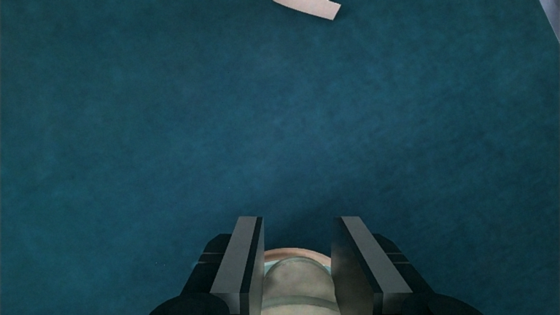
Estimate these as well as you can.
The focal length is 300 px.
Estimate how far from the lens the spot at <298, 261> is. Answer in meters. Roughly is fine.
0.08m

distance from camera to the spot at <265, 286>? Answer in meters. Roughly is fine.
0.08m

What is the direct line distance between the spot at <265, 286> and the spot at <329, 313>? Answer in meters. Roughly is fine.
0.02m

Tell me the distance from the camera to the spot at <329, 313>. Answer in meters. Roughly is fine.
0.08m

